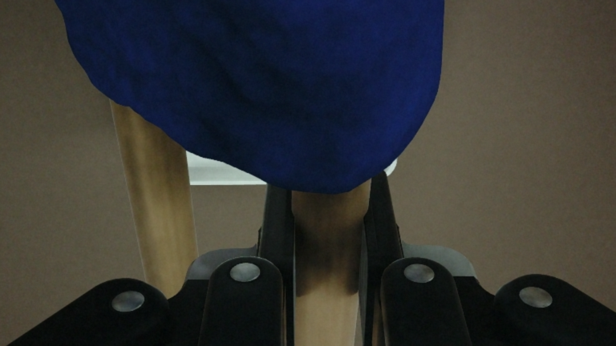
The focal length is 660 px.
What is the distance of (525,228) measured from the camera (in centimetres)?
33.8

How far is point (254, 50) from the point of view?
0.305 ft

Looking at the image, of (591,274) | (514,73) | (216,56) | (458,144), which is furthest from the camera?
(591,274)

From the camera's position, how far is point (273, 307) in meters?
0.100

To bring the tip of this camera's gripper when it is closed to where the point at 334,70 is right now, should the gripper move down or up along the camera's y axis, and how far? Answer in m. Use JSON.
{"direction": "up", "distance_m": 0.022}

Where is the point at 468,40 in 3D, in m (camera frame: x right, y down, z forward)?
(0.065, -0.054, 0.271)

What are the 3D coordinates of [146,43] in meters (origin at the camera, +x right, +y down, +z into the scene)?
(-0.027, -0.021, 0.109)

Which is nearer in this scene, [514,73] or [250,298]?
[250,298]

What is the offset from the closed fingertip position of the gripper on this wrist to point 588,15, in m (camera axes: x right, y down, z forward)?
(0.108, -0.071, 0.113)

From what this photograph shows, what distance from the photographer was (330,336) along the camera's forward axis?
14.5 cm

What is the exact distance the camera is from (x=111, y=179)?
31.6 cm

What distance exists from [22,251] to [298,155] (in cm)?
28.7

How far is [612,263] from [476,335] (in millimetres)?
288

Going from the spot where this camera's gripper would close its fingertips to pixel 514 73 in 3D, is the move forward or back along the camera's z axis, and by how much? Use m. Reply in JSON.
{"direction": "forward", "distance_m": 0.129}

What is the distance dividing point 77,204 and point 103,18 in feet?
0.752

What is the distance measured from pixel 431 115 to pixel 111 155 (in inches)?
5.79

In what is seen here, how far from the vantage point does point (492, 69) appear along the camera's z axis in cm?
28.0

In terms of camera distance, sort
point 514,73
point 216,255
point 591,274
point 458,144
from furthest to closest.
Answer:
1. point 591,274
2. point 458,144
3. point 514,73
4. point 216,255

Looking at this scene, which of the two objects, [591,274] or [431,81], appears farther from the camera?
[591,274]

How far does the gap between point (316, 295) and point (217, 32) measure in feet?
0.209

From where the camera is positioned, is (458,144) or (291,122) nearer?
(291,122)

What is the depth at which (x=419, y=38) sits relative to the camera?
99 mm

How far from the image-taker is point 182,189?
0.159 meters

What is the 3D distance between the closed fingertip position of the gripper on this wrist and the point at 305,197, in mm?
31

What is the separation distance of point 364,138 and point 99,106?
0.214 meters

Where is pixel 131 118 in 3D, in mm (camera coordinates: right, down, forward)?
(-38, -12, 142)

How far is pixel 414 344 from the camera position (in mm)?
93
